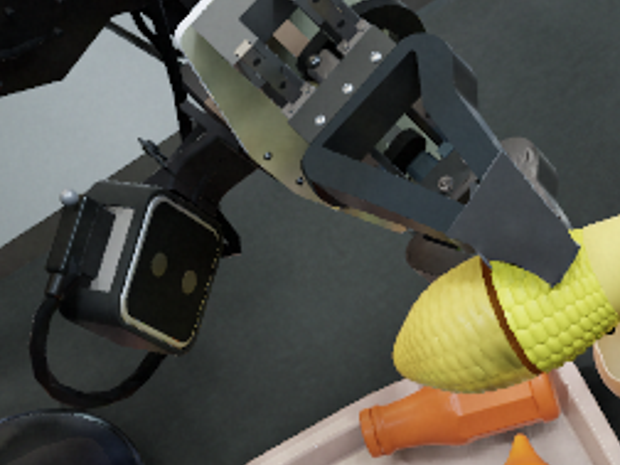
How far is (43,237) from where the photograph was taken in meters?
0.877

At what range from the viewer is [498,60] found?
0.852 meters

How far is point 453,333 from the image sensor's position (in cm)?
50.0

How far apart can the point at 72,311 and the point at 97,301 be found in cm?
1.2

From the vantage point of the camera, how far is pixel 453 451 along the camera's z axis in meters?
0.713

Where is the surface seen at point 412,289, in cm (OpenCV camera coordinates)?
(4.4, 2.4, 77.8)

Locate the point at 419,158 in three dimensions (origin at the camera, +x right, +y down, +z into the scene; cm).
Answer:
(3.5, -2.4, 58.5)

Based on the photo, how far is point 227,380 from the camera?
779mm

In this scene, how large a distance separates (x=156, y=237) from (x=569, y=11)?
1.153ft

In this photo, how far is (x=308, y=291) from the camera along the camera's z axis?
0.796 metres

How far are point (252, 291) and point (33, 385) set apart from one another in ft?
0.352

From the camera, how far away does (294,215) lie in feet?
2.723

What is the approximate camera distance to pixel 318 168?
1.681ft

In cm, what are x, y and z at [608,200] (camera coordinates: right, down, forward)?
(12.8, -1.4, 77.4)

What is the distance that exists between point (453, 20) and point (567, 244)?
0.407m

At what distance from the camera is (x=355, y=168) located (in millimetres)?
507
